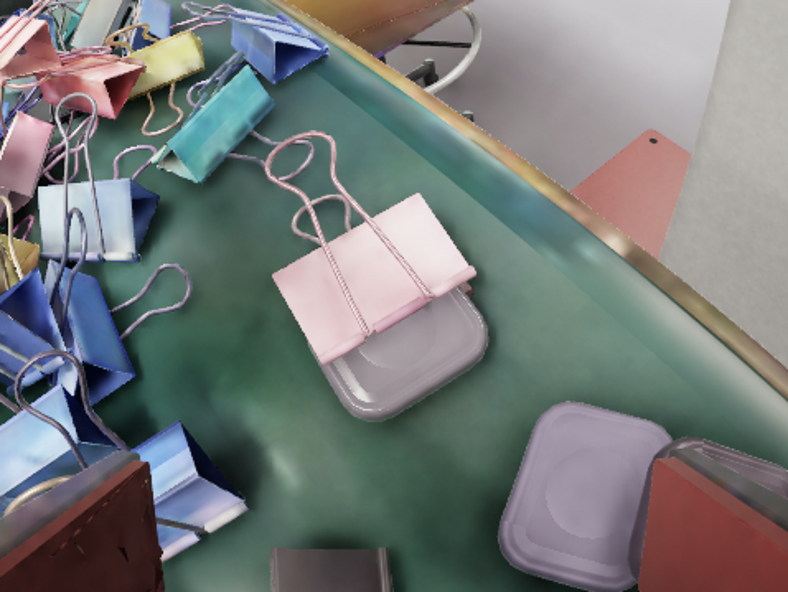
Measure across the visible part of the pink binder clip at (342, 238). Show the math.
Physical span ~ 5.1 cm
Endpoints: (273, 278), (419, 194)
Apparent span = sqrt((419 - 273)**2 + (278 - 194)**2) = 168 px
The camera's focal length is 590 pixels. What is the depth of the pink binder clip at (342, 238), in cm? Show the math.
Depth = focal length * physical span / apparent span = 590 * 5.1 / 168 = 17.9 cm
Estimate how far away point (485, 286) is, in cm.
18.7
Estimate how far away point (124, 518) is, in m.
0.061
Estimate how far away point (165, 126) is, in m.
0.269
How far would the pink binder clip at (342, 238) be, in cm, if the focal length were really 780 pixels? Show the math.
Depth = focal length * physical span / apparent span = 780 * 5.1 / 168 = 23.7 cm
